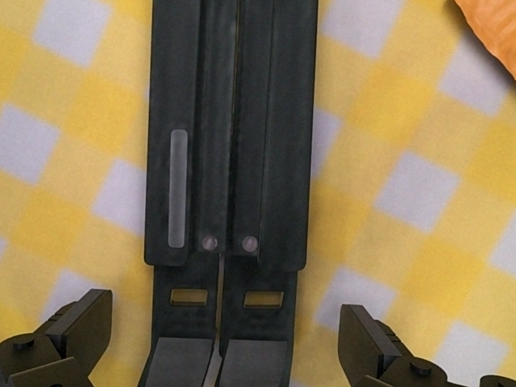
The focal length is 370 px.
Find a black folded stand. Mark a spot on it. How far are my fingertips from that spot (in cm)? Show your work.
Where the fingertips would meet: at (225, 314), depth ≈ 14.5 cm
Black folded stand: at (193, 17), depth ≈ 13.9 cm
Ahead = object depth - fingertip depth = 13.9 - 14.5 = -0.6 cm
Right of the fingertips ≈ -1.2 cm
Down from the fingertips ≈ -11.3 cm
Straight-line distance = √(ahead² + right² + down²) = √((-0.6)² + (-1.2)² + (-11.3)²) = 11.4 cm
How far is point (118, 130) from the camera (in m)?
0.160
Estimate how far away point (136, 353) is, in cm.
16.6
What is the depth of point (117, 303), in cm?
16.5
